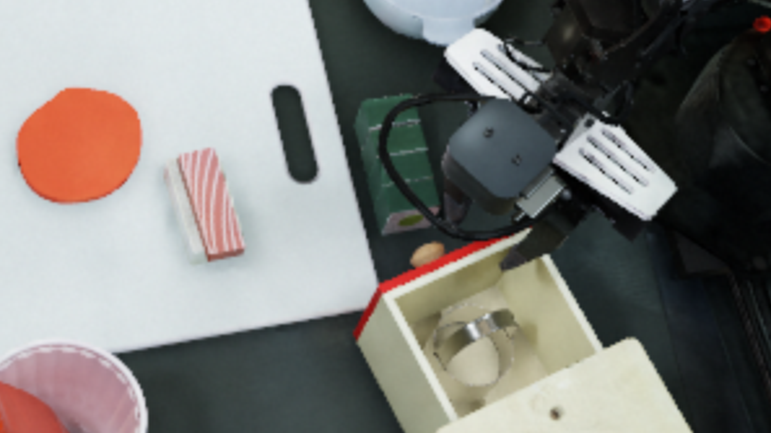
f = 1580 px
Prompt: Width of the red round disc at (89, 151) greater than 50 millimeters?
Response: Yes

